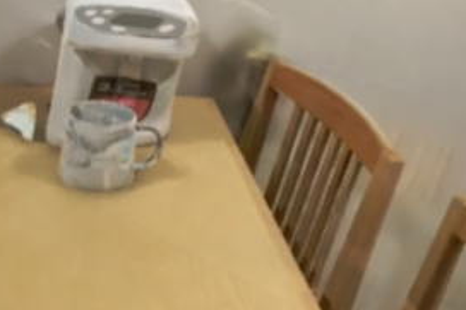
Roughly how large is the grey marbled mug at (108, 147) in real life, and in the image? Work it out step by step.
Physical size ≈ 13.5 cm
Opposite edges: (63, 142), (160, 154)
Apparent size = √((160 - 63)² + (154 - 142)²) = 98 px
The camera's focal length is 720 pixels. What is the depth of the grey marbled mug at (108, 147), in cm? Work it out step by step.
Distance = focal length × physical size / apparent size = 720 × 13.5 / 98 = 99.2 cm
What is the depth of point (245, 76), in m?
1.468
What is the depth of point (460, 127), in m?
1.699
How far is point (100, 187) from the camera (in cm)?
100.3
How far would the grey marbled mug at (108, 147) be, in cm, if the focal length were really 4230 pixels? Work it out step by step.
Distance = focal length × physical size / apparent size = 4230 × 13.5 / 98 = 582.7 cm
